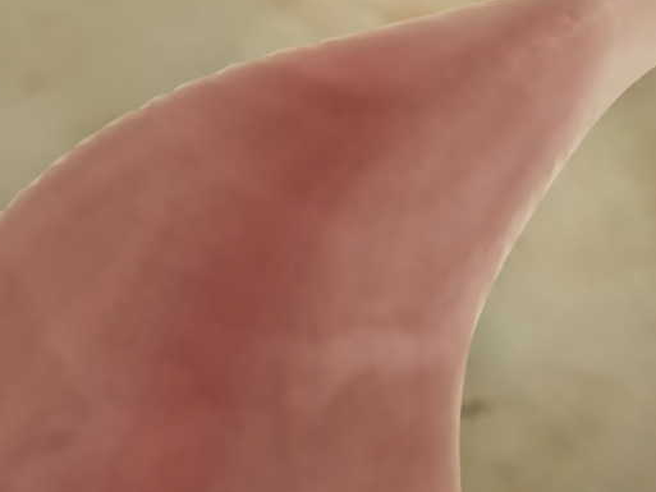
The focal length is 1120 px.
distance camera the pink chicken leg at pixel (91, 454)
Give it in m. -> Roughly 0.096 metres.
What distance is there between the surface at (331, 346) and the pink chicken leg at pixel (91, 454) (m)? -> Roughly 0.024 metres.
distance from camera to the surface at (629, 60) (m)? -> Roughly 0.129 metres.
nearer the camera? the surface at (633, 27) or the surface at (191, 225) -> The surface at (191, 225).
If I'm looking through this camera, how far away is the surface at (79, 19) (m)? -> Roughly 0.187 metres.
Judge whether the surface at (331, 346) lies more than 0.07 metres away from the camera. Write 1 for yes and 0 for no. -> 1
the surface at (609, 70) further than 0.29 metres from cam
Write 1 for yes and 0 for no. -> 0
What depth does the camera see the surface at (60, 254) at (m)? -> Roughly 0.103 metres.
